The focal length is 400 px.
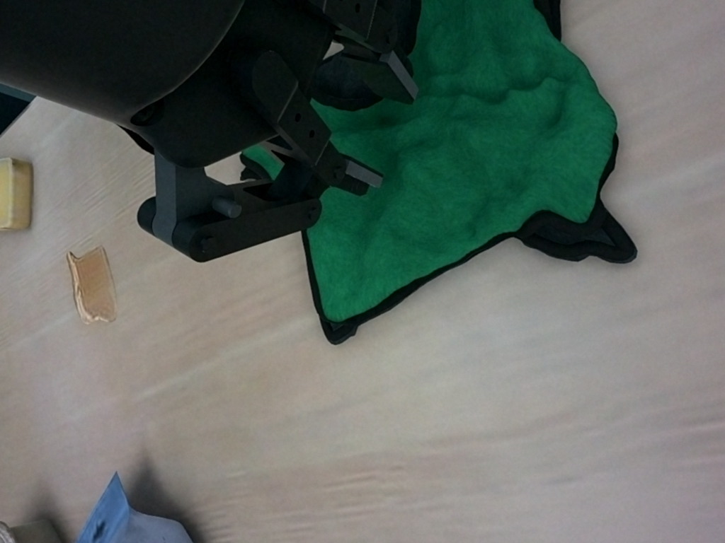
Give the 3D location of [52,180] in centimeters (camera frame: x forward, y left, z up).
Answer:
(42.5, 32.9, 9.6)

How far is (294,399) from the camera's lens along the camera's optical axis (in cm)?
28.4

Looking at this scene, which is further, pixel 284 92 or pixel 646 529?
pixel 646 529

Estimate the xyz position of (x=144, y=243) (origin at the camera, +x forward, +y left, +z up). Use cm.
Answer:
(35.8, 19.5, 2.5)

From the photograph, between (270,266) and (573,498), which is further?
(270,266)

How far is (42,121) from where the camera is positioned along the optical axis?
434mm

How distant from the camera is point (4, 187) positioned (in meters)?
0.428

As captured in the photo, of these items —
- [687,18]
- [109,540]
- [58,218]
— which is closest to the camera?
[687,18]

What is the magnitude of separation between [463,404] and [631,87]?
187mm

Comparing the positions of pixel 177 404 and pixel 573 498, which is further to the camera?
pixel 177 404

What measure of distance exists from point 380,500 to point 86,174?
15.73 inches

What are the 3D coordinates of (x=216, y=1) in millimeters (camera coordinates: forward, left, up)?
(64, 23, 43)

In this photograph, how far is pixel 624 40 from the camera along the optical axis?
199 mm

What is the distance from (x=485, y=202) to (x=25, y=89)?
0.188m

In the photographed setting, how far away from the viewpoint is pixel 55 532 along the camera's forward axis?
41.1 cm

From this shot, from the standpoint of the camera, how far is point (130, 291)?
1.198ft

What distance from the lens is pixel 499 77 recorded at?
0.656ft

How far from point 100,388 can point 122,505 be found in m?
0.115

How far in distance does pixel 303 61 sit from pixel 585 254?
0.165 m

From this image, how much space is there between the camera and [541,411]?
0.214 metres

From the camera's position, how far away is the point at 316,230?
9.47 inches

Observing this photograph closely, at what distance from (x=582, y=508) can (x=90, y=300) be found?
429 mm

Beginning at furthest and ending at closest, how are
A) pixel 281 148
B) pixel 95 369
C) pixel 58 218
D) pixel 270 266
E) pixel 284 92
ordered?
pixel 58 218
pixel 95 369
pixel 270 266
pixel 281 148
pixel 284 92
